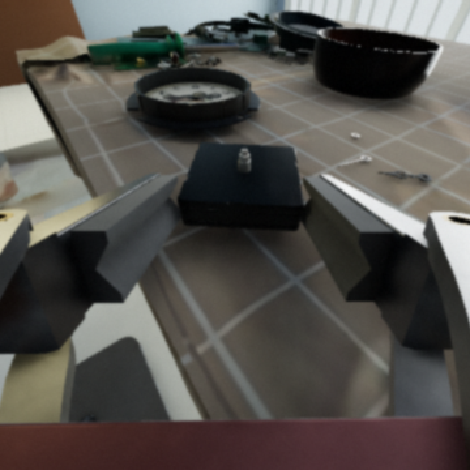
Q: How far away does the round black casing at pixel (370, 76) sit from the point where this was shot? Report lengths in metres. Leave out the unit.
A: 0.250
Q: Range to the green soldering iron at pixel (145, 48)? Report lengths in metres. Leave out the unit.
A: 0.331
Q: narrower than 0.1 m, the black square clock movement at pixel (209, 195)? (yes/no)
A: Yes.
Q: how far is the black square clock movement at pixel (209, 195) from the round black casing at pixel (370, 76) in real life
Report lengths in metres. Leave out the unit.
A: 0.242
